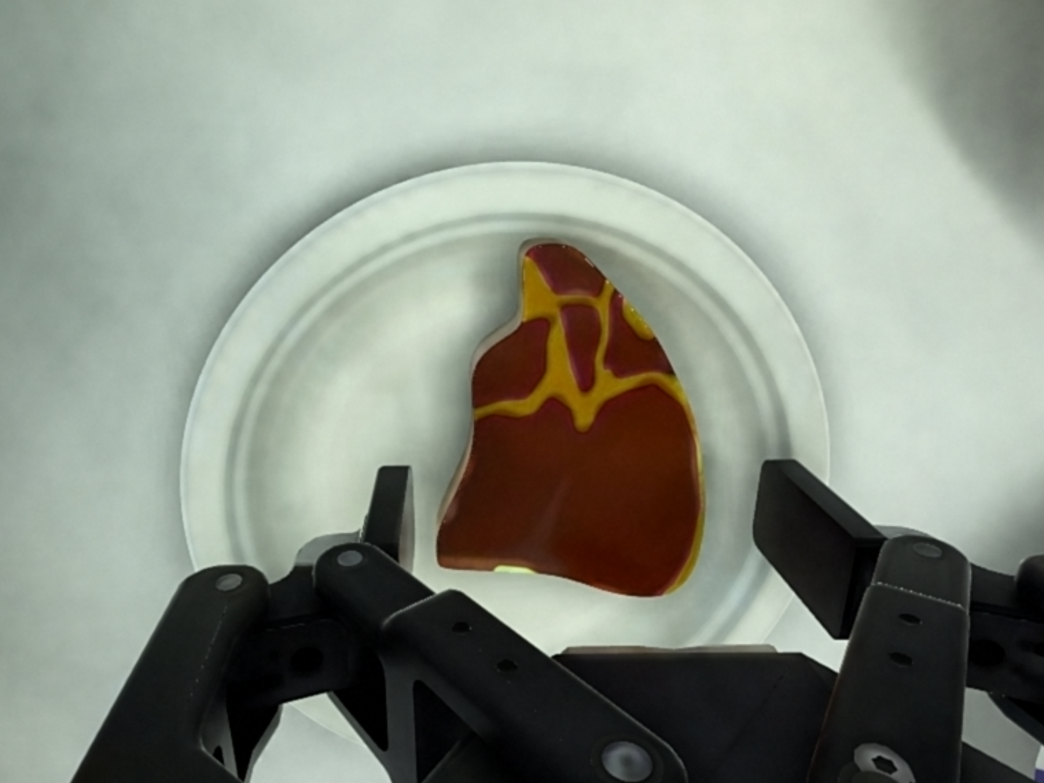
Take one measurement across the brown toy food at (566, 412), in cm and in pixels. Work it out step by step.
Real size: about 5.3 cm
Edge pixels: (471, 398), (697, 433)
Size in pixels = sqrt((697 - 471)^2 + (433 - 398)^2) = 229 px
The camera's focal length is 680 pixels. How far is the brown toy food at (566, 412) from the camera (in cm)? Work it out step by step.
Depth = focal length * real size / size in pixels = 680 * 5.3 / 229 = 15.7 cm
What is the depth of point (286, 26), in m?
0.146
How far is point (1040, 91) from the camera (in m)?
0.159
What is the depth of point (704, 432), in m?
0.172
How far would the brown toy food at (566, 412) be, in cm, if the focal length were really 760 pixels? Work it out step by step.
Depth = focal length * real size / size in pixels = 760 * 5.3 / 229 = 17.6 cm
